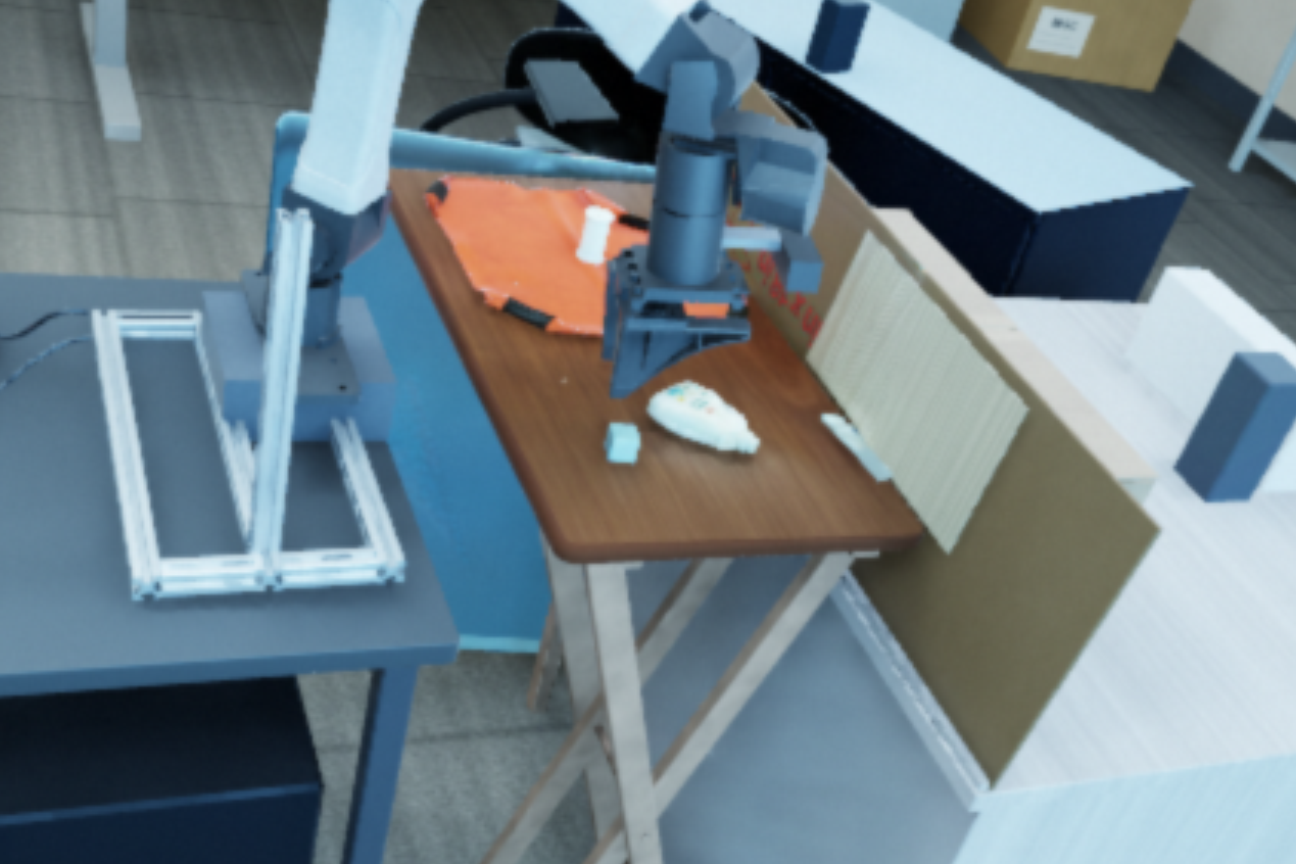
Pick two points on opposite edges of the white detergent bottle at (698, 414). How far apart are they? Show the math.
Physical size ≈ 9.9 cm
Opposite edges: (656, 393), (758, 444)
Apparent size = √((758 - 656)² + (444 - 393)²) = 114 px
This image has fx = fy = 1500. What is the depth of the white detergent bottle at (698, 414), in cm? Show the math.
Depth = focal length · physical size / apparent size = 1500 · 9.9 / 114 = 130.3 cm
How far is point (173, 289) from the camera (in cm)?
140.6
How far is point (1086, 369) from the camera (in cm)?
188.2
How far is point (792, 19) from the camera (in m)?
2.473
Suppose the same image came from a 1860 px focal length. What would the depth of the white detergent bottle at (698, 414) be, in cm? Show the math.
Depth = focal length · physical size / apparent size = 1860 · 9.9 / 114 = 161.5 cm
